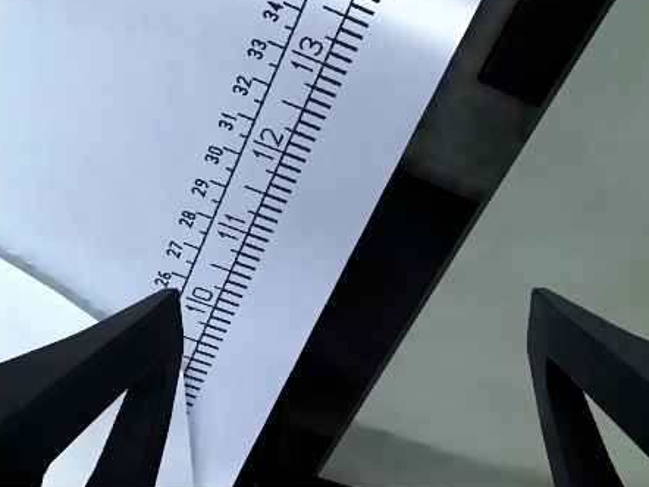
Q1. what's the real distance the spot at pixel (x=546, y=209) to the spot at pixel (x=463, y=423)
Use millimetres. Answer in JSON.
A1. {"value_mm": 199}

Q2. How far from the spot at pixel (x=552, y=160) is the spot at pixel (x=85, y=137) (millimetres)? Answer in JSON.
A2. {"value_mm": 383}

Q3. Tell me the distance from the viewpoint to the spot at pixel (x=169, y=364). Use millimetres. Answer in JSON.
A3. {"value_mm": 147}

Q4. Looking at this photo, would you say the spot at pixel (x=626, y=137) is nearer to the camera than the spot at pixel (x=85, y=137)? Answer in JSON.
A4. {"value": false}

Q5. Please report the distance between the lens and the spot at pixel (x=463, y=423). Use millimetres. Answer in JSON.
A5. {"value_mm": 625}

